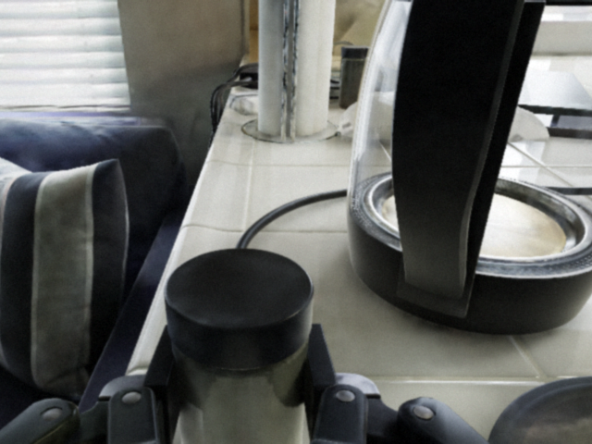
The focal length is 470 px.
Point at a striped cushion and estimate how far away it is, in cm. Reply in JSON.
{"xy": [58, 262], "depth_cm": 79.2}
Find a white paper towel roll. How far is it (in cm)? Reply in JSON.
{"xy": [295, 98], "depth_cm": 55.1}
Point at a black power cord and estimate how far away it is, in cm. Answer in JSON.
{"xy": [317, 197], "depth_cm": 40.4}
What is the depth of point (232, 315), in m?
0.128
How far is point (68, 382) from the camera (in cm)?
82.4
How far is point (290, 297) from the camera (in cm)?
13.6
